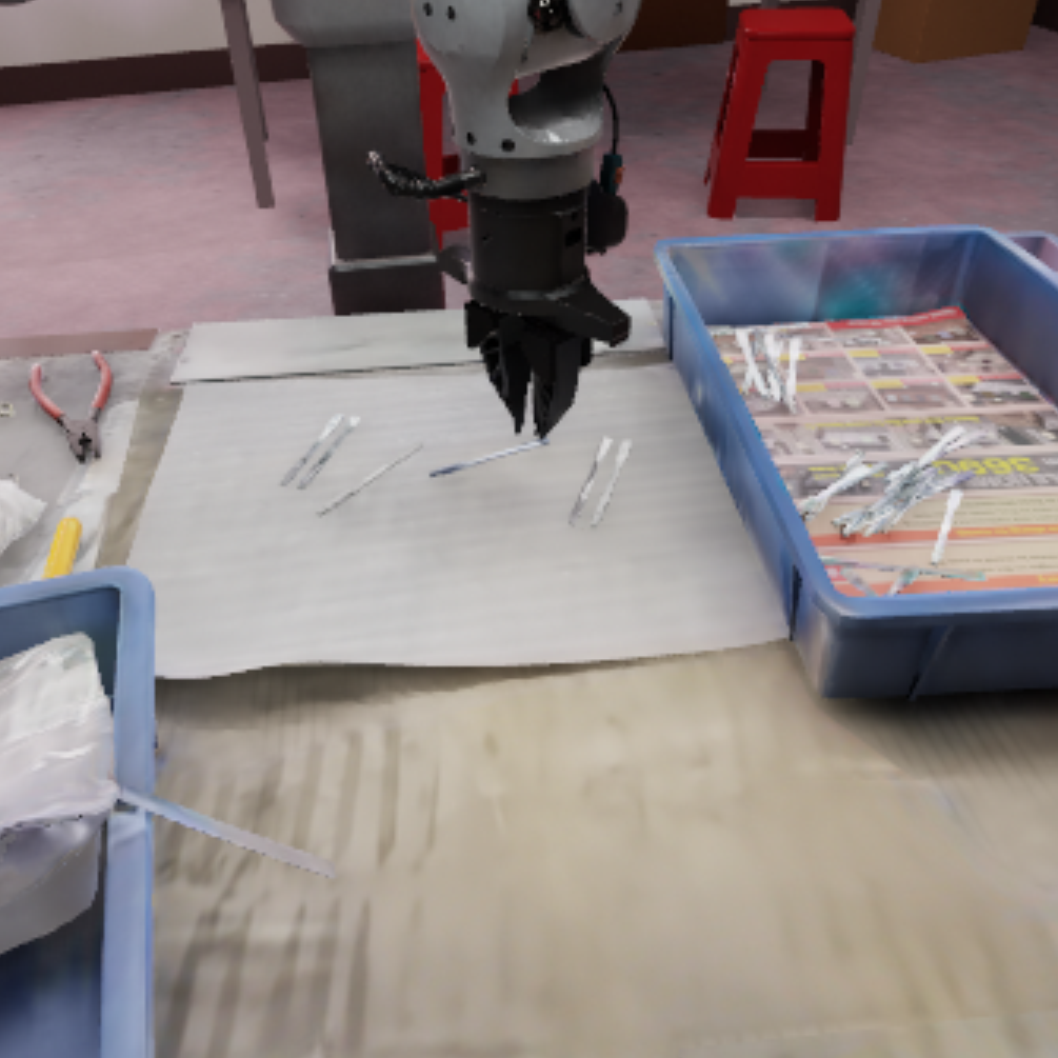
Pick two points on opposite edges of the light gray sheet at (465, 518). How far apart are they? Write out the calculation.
Real span ~ 39.3 cm
Edge pixels: (136, 534), (735, 506)
Apparent span = sqrt((735 - 136)**2 + (534 - 506)**2) = 600 px
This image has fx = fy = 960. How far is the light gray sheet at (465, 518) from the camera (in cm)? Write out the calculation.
Depth = focal length * real span / apparent span = 960 * 39.3 / 600 = 62.9 cm
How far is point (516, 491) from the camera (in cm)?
64.8
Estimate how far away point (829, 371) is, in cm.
75.2
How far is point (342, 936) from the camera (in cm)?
41.0
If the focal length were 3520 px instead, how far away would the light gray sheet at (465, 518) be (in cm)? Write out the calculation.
Depth = focal length * real span / apparent span = 3520 * 39.3 / 600 = 230.6 cm
